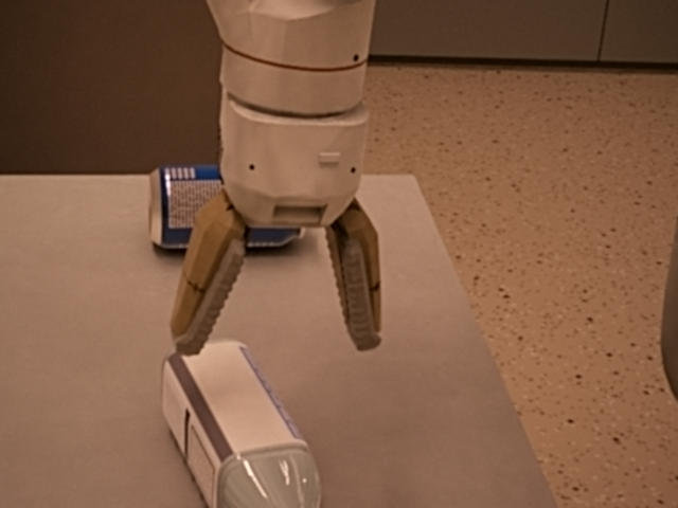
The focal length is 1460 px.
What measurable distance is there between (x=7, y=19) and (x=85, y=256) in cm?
167.4

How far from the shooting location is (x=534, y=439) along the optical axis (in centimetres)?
250.1

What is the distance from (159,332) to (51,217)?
0.204 meters

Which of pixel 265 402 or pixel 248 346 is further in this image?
pixel 248 346

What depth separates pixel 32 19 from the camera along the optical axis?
272.2cm

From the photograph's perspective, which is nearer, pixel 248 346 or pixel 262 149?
pixel 262 149

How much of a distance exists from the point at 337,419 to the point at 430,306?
0.574 feet

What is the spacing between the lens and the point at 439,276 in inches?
45.84

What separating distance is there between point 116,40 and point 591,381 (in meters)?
1.098

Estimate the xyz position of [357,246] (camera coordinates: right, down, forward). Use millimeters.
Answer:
(11, -5, 843)

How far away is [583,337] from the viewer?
2.816 meters

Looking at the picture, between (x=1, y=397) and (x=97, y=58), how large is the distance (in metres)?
1.876

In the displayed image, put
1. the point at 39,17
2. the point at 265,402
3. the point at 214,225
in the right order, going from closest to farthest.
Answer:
the point at 214,225 < the point at 265,402 < the point at 39,17

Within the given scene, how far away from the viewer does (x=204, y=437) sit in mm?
864

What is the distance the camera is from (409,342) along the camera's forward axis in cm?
107.3

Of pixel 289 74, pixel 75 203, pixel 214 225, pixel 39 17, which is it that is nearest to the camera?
pixel 289 74

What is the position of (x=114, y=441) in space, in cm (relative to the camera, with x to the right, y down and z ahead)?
(-14.5, 12.1, 94.0)

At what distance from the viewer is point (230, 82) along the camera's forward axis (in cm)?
79.4

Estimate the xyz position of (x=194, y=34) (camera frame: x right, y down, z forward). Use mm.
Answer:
(-276, -420, 2781)

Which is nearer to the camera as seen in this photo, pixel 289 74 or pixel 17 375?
pixel 289 74

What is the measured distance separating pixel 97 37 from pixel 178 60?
0.159 m

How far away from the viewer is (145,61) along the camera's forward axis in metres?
2.794

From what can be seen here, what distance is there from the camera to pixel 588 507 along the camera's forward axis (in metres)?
2.343
